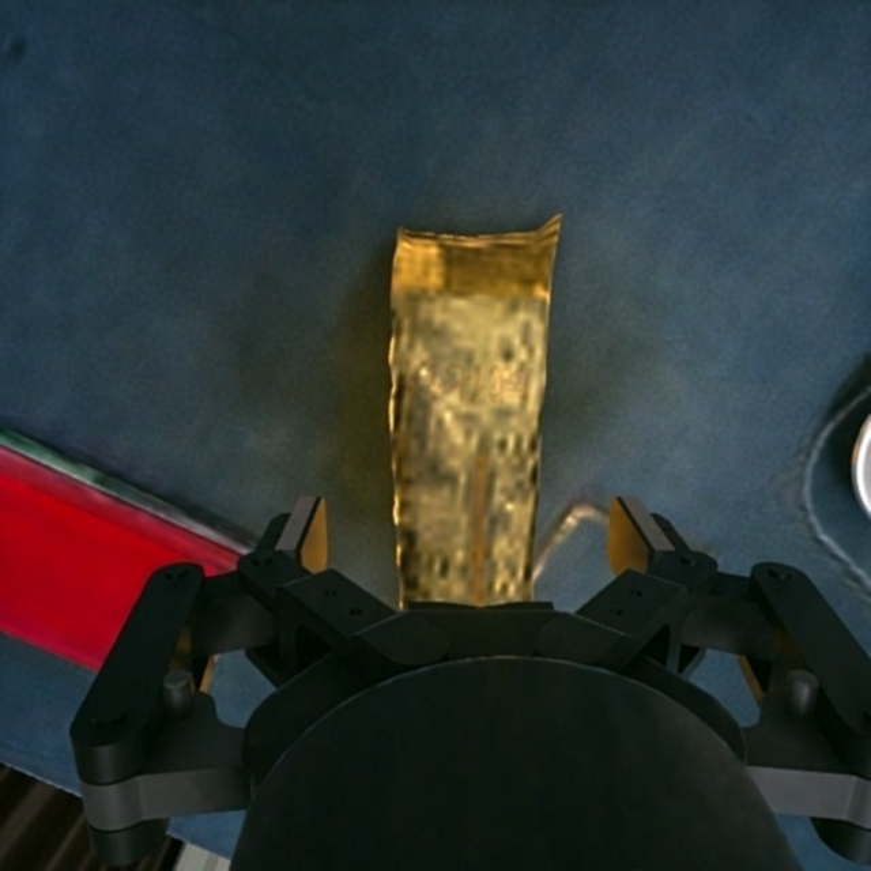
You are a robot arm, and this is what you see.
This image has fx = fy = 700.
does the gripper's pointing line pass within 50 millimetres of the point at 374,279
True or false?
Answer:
False
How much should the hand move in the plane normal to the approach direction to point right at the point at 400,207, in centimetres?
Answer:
Left by 2 centimetres, up by 9 centimetres
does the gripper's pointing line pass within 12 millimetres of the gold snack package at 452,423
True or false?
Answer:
False
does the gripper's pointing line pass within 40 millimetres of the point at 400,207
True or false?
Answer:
False
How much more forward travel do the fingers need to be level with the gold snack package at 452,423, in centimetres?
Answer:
1 centimetre
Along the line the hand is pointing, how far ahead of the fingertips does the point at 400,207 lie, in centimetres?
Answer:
5 centimetres
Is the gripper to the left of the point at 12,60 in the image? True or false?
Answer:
False
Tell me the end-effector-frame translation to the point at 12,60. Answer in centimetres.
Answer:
Left by 14 centimetres, up by 14 centimetres, forward by 5 centimetres
